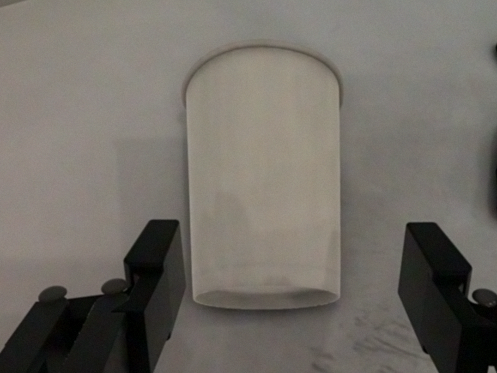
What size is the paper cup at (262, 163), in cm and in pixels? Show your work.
Real span ~ 10.4 cm
Opposite edges: (262, 38), (262, 309)
Span in the image = 309 - 38 = 271 px
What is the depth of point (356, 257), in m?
0.19
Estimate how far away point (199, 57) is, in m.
0.25
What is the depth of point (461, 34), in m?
0.28
